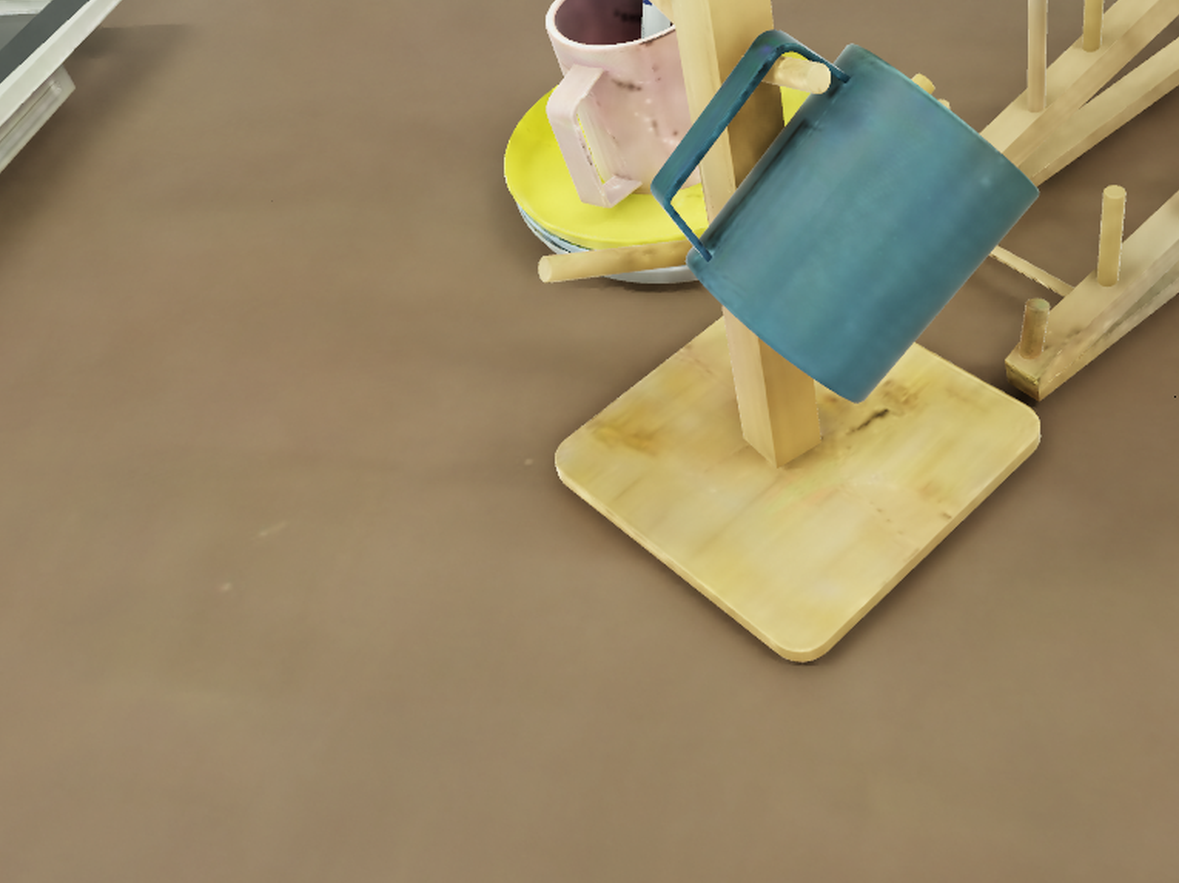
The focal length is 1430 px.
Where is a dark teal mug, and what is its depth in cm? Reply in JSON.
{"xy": [893, 247], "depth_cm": 46.1}
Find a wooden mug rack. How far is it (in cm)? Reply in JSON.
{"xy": [890, 469], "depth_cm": 61.0}
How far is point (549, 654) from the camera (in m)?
0.582
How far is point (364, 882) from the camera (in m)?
0.522
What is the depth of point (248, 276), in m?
0.802
